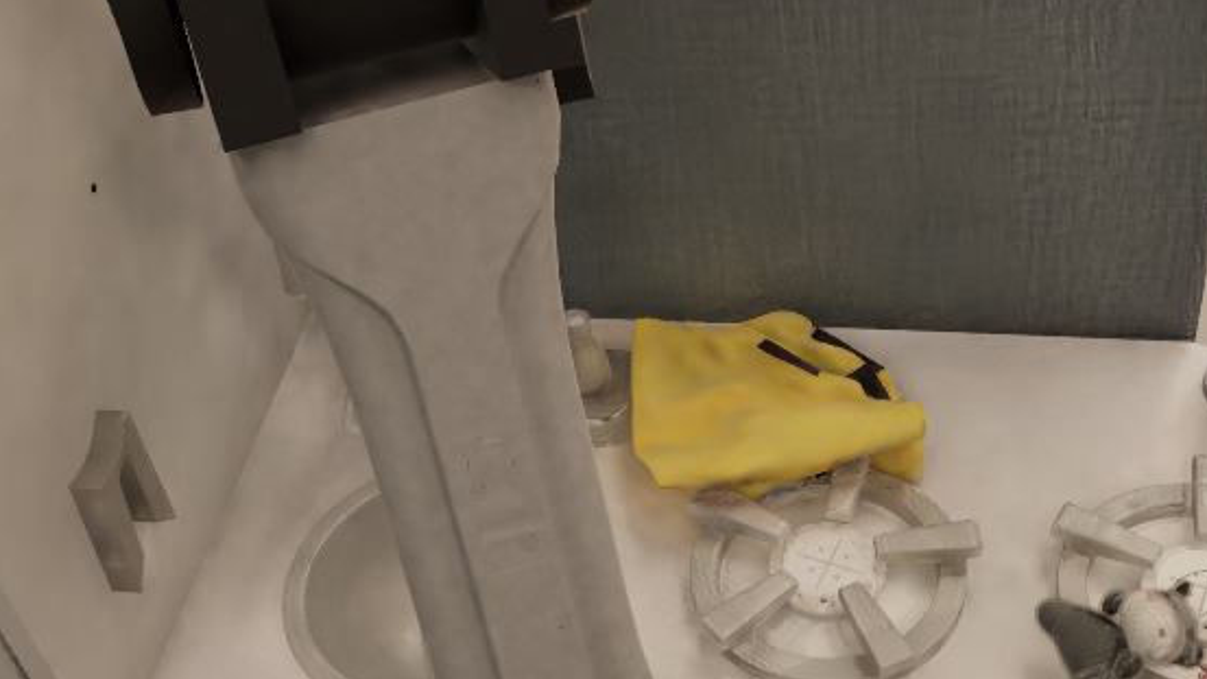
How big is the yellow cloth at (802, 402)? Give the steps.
Actual size ≈ 13.7 cm
Endpoints: (633, 413), (901, 396)
Apparent size = √((901 - 633)² + (413 - 396)²) = 269 px
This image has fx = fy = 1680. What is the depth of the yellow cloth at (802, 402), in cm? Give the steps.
Distance from the camera = focal length × actual size / apparent size = 1680 × 13.7 / 269 = 85.6 cm
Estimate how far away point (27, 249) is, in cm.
65.6
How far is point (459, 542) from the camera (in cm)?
35.9
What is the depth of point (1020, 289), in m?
0.87
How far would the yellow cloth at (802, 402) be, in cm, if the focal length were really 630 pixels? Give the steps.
Distance from the camera = focal length × actual size / apparent size = 630 × 13.7 / 269 = 32.1 cm
